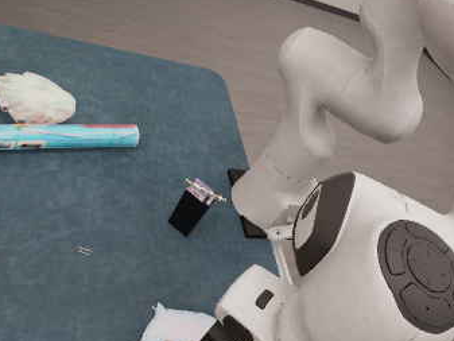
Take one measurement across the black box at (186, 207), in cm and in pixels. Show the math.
Actual size ≈ 5.2 cm
Opposite edges: (178, 202), (201, 218)
Size in the image = √((201 − 178)² + (218 − 202)²) = 28 px
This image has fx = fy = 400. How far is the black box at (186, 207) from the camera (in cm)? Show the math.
Distance = focal length × actual size ÷ size in the image = 400 × 5.2 ÷ 28 = 74.3 cm
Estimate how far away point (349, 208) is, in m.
0.33
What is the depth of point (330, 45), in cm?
64.3
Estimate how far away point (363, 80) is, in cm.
61.7
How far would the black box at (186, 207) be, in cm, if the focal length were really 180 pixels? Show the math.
Distance = focal length × actual size ÷ size in the image = 180 × 5.2 ÷ 28 = 33.4 cm
